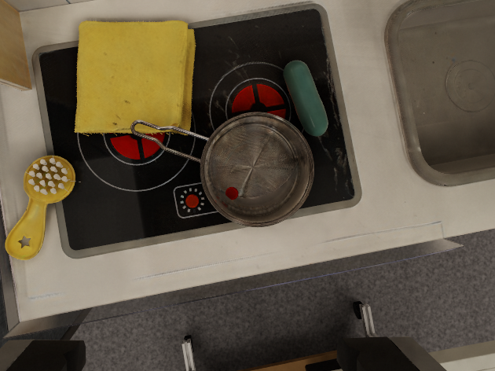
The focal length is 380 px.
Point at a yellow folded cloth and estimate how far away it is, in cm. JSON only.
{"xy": [145, 57], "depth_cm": 34.6}
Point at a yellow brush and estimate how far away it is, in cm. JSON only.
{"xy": [41, 182], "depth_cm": 31.5}
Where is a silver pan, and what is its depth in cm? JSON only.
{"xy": [266, 188], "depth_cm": 35.1}
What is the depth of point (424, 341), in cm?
100.0
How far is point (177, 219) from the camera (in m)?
0.349
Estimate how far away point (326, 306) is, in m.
0.993
